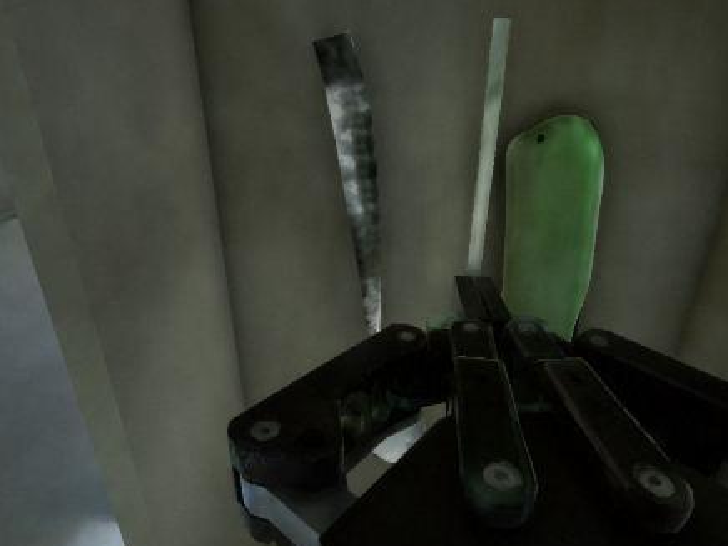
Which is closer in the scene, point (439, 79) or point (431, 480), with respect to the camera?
point (431, 480)

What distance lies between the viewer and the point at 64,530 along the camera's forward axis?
237mm

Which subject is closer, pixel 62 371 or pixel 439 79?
pixel 439 79

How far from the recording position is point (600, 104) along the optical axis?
18.3cm

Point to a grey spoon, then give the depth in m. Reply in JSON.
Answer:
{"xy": [329, 57], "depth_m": 0.155}

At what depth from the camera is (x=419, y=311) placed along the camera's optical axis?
22.3 cm

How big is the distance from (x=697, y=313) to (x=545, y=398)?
0.17 m

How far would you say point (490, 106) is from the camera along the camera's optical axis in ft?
0.46

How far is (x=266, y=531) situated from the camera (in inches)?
3.55

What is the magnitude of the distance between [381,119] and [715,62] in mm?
140

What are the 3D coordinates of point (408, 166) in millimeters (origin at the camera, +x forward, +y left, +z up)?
(196, -20, 48)

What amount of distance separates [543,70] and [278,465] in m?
0.18

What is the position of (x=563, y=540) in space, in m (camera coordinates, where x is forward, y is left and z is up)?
(0.066, -0.032, -0.042)

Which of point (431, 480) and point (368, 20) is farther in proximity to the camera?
point (368, 20)

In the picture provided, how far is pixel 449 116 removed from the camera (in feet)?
0.62

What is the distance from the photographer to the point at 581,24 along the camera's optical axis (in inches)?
6.79

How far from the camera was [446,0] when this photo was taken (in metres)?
0.17
